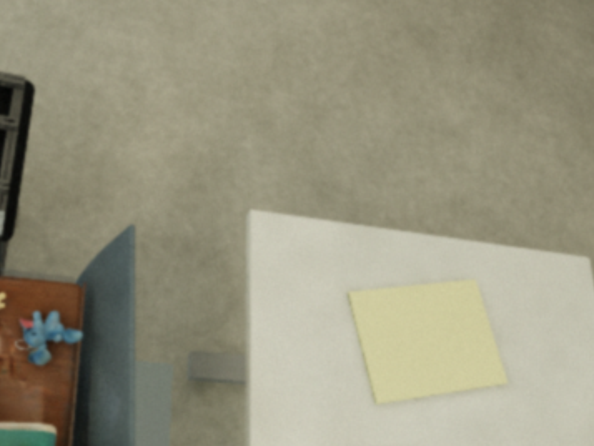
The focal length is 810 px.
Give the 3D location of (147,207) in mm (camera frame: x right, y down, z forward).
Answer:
(-414, -43, 2241)

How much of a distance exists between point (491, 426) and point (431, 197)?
120.3 cm

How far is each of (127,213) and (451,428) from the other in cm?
112.7

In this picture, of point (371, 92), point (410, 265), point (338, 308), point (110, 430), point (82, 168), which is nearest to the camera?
point (110, 430)

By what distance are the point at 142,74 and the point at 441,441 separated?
147.1 centimetres

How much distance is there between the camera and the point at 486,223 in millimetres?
2632

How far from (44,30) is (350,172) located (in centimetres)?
99.9

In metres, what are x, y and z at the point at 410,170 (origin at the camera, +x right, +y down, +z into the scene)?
(0.359, -0.165, 2.616)

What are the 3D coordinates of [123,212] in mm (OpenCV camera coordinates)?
(-472, -29, 2210)

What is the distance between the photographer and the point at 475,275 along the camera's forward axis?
1621mm

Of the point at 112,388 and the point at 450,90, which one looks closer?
the point at 112,388

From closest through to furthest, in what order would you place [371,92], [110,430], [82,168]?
[110,430], [82,168], [371,92]

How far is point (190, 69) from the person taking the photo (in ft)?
8.167

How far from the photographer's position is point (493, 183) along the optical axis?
8.902 ft

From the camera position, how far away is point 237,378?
81.94 inches

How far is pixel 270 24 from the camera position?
8.775 ft

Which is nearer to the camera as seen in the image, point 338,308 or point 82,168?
point 338,308

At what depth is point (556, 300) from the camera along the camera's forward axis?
1665 mm

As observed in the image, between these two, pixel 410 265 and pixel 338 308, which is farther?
pixel 410 265

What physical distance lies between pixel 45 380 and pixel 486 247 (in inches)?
35.15

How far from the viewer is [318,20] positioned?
275.3 centimetres

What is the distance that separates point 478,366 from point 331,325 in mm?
295

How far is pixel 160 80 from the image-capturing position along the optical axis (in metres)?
2.434
